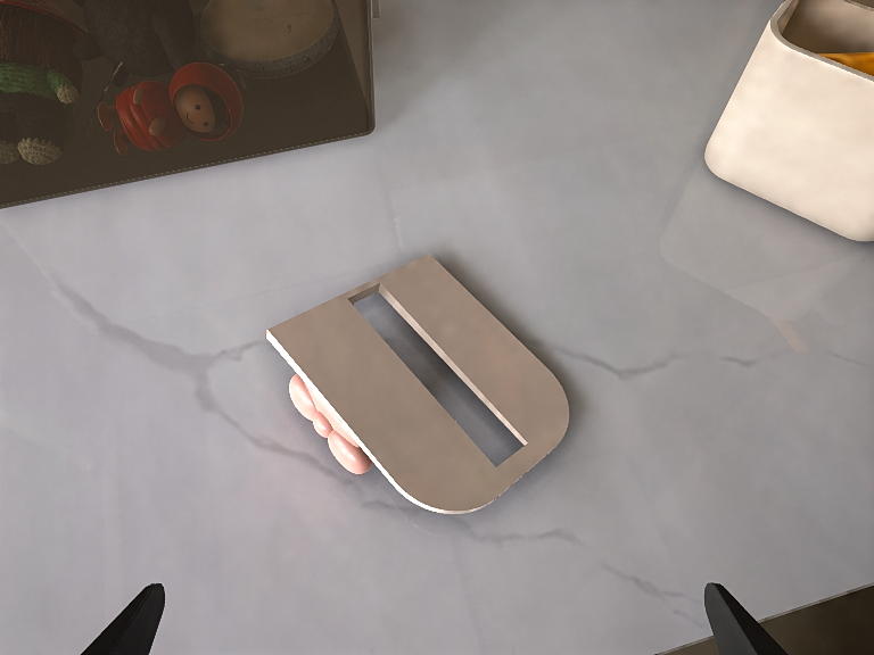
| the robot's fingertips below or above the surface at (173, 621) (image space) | above |
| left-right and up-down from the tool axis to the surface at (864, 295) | 25.8 centimetres to the right; 5.6 centimetres down |
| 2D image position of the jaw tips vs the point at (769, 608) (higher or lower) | higher |
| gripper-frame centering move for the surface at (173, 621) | 12.4 centimetres to the left; 16.1 centimetres down |
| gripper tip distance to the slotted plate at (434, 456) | 17.4 centimetres |
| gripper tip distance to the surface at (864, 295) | 36.3 centimetres |
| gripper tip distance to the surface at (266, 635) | 20.7 centimetres |
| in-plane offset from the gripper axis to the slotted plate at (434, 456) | 0.1 centimetres to the left; 9.5 centimetres down |
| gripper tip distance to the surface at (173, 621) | 22.9 centimetres |
